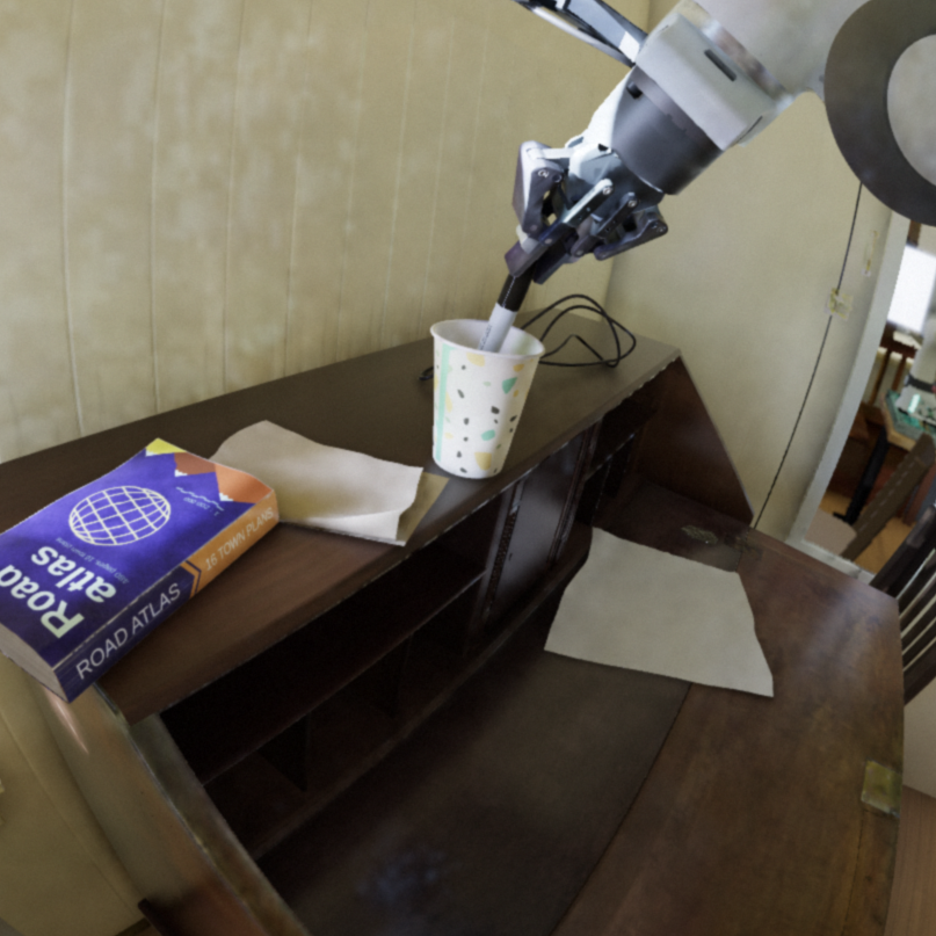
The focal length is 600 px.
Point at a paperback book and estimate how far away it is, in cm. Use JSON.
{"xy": [77, 568], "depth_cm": 28.1}
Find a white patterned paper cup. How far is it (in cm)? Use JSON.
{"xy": [483, 398], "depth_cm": 43.8}
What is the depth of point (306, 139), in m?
0.565
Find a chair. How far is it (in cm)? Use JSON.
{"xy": [912, 554], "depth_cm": 90.9}
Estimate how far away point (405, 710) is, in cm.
54.1
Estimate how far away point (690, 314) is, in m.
1.308
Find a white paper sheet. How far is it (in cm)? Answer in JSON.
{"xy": [622, 597], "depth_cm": 73.0}
